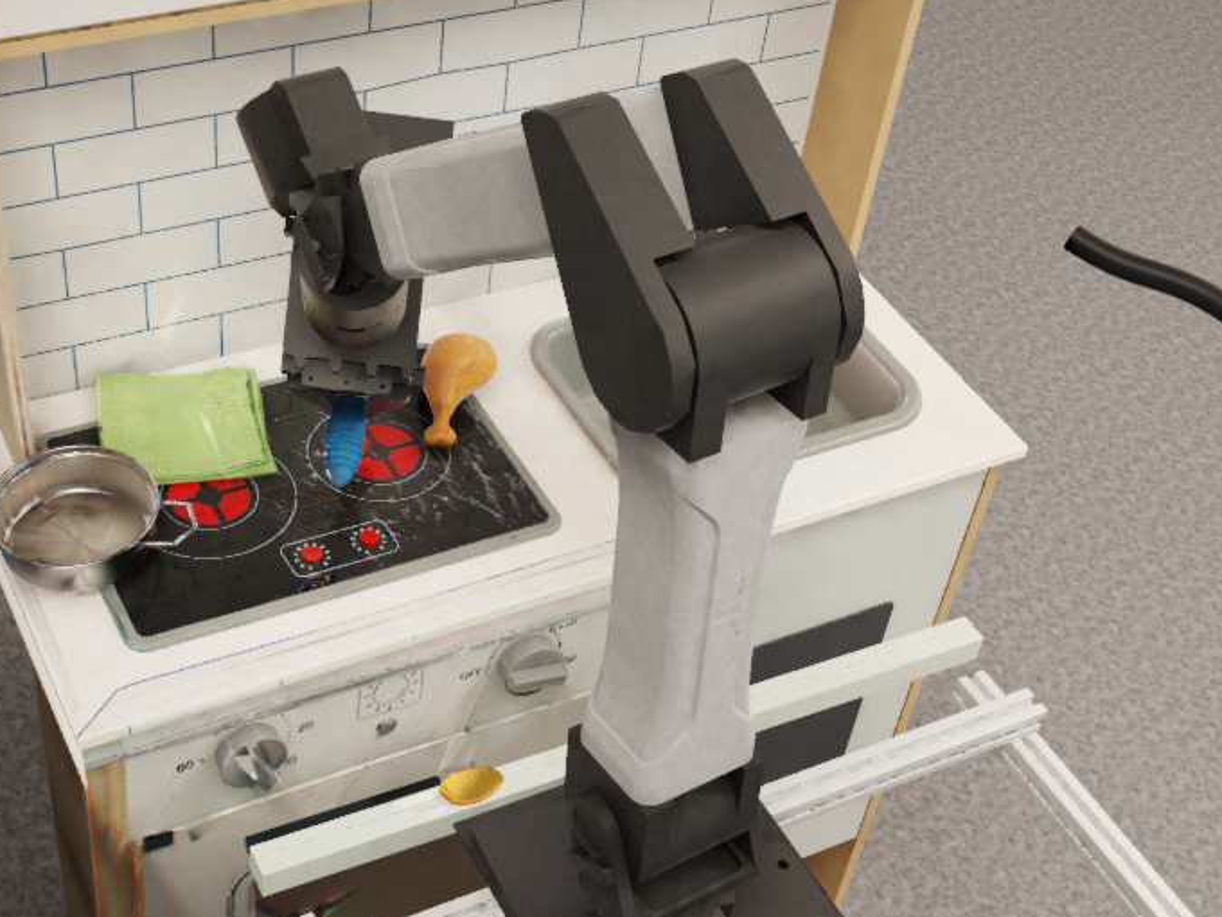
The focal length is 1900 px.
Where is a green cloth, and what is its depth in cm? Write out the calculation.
Position in the image: (211, 412)
Edges: (99, 431), (263, 421)
Apparent size = sqrt((263 - 99)^2 + (431 - 421)^2) = 164 px
Physical size: about 10.3 cm
Distance from the camera = focal length * physical size / apparent size = 1900 * 10.3 / 164 = 119.3 cm
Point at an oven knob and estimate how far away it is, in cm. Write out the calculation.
Position in the image: (245, 757)
Edges: (214, 751), (285, 759)
Apparent size = sqrt((285 - 214)^2 + (759 - 751)^2) = 71 px
Physical size: about 4.2 cm
Distance from the camera = focal length * physical size / apparent size = 1900 * 4.2 / 71 = 112.4 cm
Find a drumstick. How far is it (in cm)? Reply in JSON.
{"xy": [469, 362], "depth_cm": 123.3}
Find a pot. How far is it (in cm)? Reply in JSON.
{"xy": [70, 506], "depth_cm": 114.6}
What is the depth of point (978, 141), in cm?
276.3
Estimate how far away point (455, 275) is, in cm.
131.5
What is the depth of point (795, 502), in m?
1.220
